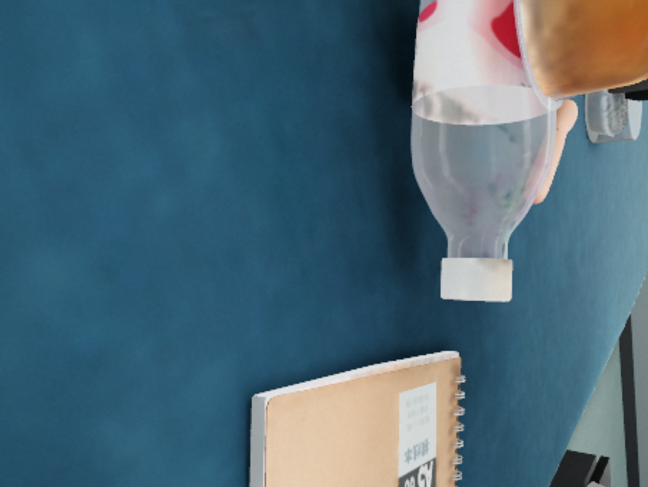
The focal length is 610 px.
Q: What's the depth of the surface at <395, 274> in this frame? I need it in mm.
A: About 278 mm.
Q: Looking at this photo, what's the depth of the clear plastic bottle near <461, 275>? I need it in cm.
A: About 26.1 cm.
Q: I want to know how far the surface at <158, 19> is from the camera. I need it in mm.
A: About 175 mm.
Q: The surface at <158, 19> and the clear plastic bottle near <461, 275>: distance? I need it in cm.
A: About 15.5 cm.
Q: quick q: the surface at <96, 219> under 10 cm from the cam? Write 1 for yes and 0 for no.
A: 0
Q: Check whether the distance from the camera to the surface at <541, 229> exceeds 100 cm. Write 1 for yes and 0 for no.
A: 0
